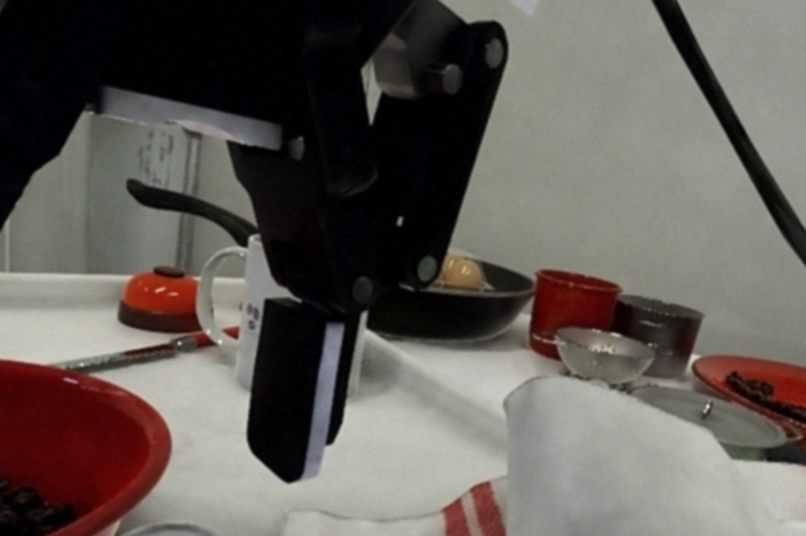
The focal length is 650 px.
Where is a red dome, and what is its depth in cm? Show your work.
Position in the image: (162, 294)
Opposite edges: (160, 266), (160, 333)
Apparent size = 333 - 266 = 67 px
Actual size ~ 5.5 cm
Depth = focal length * actual size / apparent size = 650 * 5.5 / 67 = 53.4 cm
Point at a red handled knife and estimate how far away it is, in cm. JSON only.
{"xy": [198, 339], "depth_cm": 47.5}
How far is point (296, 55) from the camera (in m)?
0.105
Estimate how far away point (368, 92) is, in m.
1.068
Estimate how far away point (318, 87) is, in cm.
10.9
